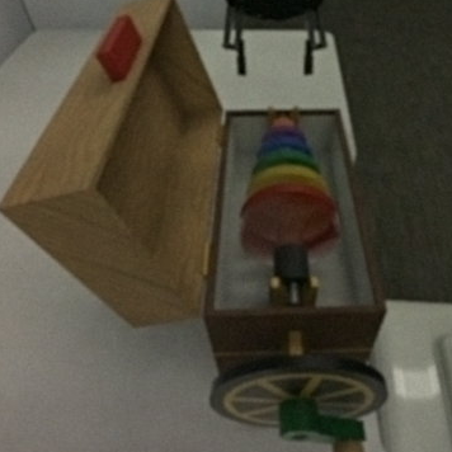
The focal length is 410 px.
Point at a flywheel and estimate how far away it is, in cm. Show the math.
Position in the image: (260, 399)
Edges: (209, 399), (385, 379)
Apparent size = sqrt((385 - 209)^2 + (399 - 379)^2) = 177 px
True size ≈ 9.1 cm
Distance = focal length * true size / apparent size = 410 * 9.1 / 177 = 21.1 cm
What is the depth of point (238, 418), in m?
0.237
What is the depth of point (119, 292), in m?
0.200
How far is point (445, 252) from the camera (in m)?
1.359
